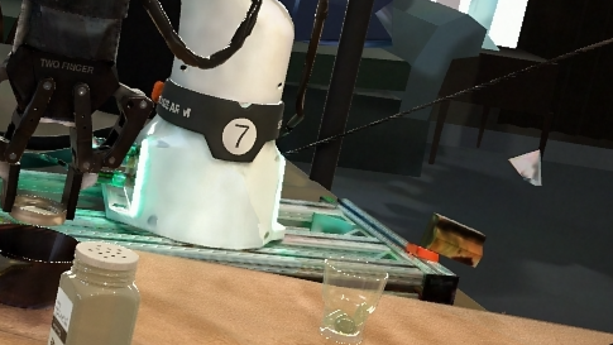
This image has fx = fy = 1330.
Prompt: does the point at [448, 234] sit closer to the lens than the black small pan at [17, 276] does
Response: no

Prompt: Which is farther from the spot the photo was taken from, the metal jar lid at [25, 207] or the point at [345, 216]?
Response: the point at [345, 216]

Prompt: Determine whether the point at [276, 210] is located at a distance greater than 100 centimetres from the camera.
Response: yes

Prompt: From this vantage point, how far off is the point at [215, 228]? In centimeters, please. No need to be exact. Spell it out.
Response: one hundred twenty-six centimetres

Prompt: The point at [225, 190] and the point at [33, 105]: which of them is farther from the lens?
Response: the point at [225, 190]

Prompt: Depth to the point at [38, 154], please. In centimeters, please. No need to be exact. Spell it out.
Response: one hundred twenty-nine centimetres

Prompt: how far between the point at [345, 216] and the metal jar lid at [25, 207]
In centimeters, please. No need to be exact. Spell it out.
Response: fifty-nine centimetres

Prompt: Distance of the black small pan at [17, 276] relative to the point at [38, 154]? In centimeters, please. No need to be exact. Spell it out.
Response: thirty-seven centimetres

